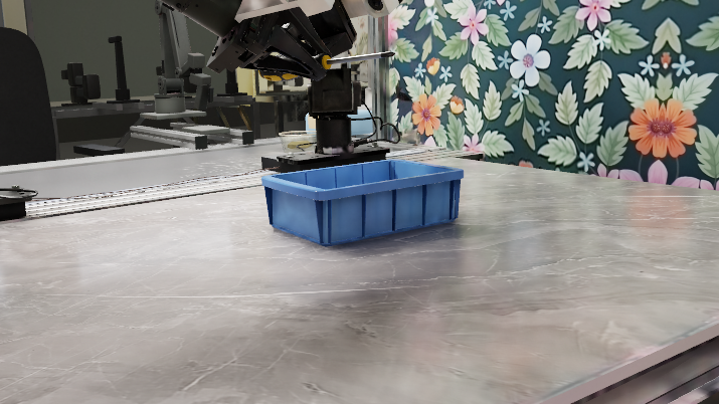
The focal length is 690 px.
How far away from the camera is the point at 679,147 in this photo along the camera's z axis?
1063mm

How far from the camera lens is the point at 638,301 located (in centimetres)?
53.6

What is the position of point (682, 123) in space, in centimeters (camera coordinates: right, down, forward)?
(47.4, -11.7, 105.5)

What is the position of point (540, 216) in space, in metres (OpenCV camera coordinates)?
(0.208, 0.017, 0.818)

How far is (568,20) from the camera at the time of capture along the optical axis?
118.5 centimetres

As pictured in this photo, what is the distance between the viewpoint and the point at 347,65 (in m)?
1.14

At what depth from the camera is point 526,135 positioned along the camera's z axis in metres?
1.28

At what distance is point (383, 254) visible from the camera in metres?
0.67

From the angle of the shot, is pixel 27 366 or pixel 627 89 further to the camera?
pixel 627 89

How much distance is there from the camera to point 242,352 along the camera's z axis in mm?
451

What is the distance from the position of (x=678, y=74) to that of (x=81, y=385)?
3.121 ft

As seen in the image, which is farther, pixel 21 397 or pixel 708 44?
pixel 708 44

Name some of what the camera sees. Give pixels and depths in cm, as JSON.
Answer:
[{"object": "blue bin", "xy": [420, 192], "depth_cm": 76.5}]

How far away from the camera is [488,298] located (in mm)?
545

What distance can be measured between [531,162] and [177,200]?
652mm

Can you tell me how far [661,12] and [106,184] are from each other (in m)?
0.92

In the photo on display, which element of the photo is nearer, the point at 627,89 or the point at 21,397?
the point at 21,397

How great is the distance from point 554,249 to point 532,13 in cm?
68.9
